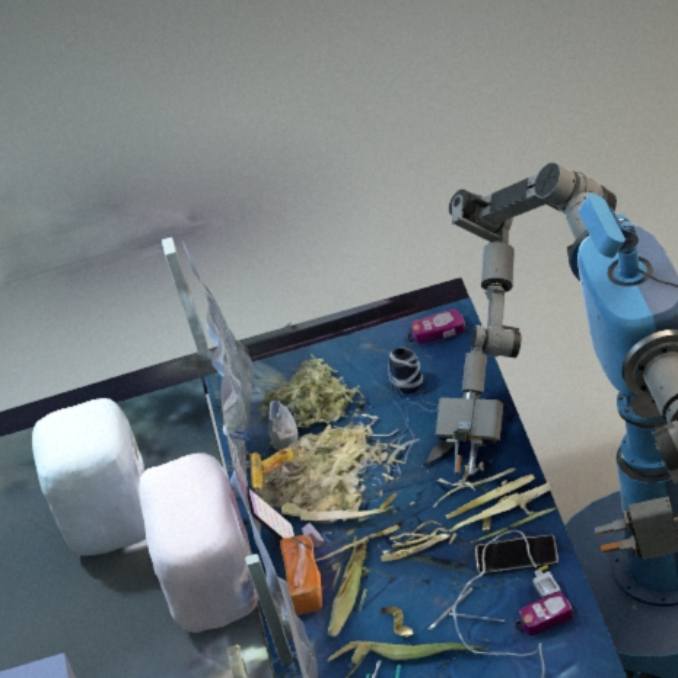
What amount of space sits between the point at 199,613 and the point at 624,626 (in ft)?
3.398

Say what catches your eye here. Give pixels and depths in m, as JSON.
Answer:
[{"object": "phone", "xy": [263, 512], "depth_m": 4.308}, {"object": "white rounded block", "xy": [188, 515], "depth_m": 4.132}, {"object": "orange rounded block", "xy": [302, 565], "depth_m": 4.231}, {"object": "thin translucent grey sheet", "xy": [242, 371], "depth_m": 4.742}, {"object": "magenta rounded box", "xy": [432, 331], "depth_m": 4.734}]

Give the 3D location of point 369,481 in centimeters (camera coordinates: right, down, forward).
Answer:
(6.8, 31.6, 447.1)

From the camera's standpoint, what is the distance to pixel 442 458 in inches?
176.32

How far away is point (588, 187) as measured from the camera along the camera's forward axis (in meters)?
4.385

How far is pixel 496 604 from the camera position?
415.6 cm

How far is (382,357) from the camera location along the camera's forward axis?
474.6 cm

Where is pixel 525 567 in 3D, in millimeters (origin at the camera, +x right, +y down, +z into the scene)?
(387, 475, 4199)

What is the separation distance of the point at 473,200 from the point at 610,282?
54.6 cm

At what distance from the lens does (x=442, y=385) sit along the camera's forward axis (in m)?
4.642

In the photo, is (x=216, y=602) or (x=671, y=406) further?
(x=216, y=602)

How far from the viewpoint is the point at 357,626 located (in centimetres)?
418.6

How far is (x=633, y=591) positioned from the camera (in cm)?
465.3

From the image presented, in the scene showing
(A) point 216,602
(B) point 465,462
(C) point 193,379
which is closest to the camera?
(A) point 216,602

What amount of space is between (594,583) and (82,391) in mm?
1308

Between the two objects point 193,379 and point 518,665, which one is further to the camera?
point 193,379

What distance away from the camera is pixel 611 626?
4606mm

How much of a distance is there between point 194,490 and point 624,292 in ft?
3.181
